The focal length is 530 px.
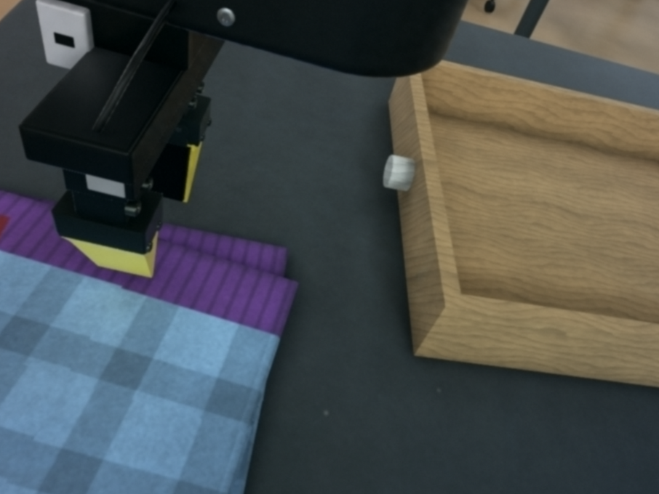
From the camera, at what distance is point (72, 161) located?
0.399ft

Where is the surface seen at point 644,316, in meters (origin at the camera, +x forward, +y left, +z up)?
(0.287, -0.173, -0.038)

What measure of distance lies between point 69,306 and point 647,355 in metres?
0.25

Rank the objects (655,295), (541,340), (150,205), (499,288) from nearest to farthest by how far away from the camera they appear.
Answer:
(150,205) → (541,340) → (499,288) → (655,295)

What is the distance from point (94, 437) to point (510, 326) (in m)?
0.17

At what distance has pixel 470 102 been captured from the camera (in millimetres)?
373

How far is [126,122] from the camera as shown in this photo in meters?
0.12

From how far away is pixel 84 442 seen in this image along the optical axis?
18.0 cm

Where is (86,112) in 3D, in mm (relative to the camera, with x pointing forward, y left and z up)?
(124, 55, 31)

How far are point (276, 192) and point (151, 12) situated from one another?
0.545ft

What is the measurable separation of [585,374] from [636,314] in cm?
6.0

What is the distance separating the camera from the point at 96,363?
0.653ft

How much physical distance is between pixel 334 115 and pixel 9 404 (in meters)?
0.25

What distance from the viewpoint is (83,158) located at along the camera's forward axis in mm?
121

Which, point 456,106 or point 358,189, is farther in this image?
point 456,106

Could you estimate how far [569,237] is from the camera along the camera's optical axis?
0.32 metres

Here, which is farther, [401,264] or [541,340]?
[401,264]

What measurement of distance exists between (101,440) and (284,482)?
0.07 meters

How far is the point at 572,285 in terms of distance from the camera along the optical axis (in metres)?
0.29

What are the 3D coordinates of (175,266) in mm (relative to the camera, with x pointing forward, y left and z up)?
(236, 68, -9)

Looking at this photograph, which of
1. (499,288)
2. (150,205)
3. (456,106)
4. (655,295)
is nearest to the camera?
(150,205)

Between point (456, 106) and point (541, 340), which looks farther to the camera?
point (456, 106)

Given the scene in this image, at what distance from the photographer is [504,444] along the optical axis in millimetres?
223
